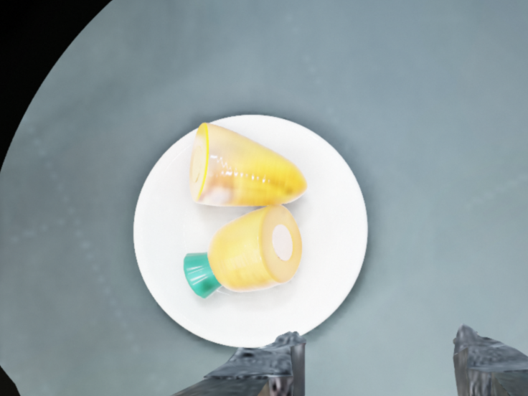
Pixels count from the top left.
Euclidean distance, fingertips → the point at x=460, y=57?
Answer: About 19.7 cm
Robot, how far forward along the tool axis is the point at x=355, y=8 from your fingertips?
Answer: About 20.6 cm
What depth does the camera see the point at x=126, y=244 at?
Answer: About 31.4 cm
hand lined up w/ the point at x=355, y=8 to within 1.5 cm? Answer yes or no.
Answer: No
